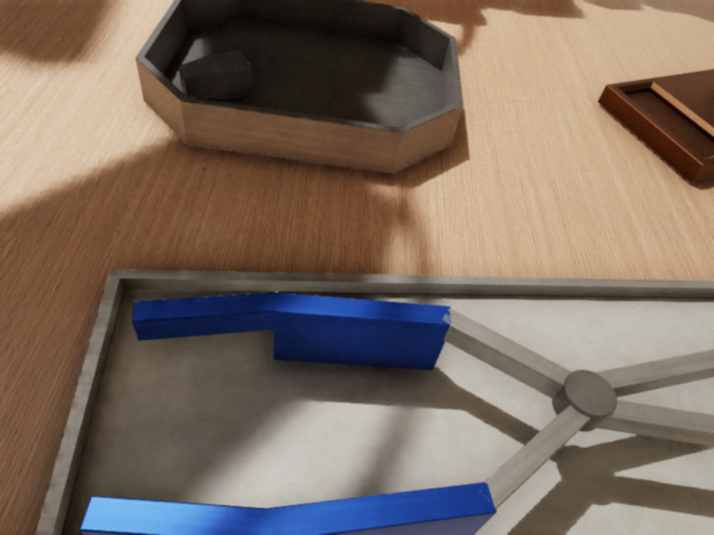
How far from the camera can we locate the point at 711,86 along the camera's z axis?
27.2 centimetres

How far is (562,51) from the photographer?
0.989 ft

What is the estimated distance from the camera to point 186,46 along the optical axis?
0.250 metres

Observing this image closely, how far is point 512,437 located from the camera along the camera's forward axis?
0.143m

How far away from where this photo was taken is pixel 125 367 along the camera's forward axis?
0.467ft

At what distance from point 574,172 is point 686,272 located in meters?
0.060

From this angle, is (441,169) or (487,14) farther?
(487,14)

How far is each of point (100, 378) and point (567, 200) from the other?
0.177 m

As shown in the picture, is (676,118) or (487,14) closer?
(676,118)

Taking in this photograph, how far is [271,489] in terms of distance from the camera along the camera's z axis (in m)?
0.127

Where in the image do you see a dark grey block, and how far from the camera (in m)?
(213,68), 0.217 m

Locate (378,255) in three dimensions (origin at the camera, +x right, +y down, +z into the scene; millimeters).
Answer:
(7, -4, 185)

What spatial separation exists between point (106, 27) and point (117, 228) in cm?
13.6

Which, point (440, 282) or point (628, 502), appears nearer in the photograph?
point (628, 502)

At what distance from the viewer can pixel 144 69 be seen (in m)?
0.207

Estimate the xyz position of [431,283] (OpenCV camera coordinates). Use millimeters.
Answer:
(23, 5, 167)

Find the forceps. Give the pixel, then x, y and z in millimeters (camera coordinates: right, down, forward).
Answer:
[336,333], at (-5, 17, 136)

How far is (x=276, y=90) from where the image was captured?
0.235m

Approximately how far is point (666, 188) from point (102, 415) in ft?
0.742
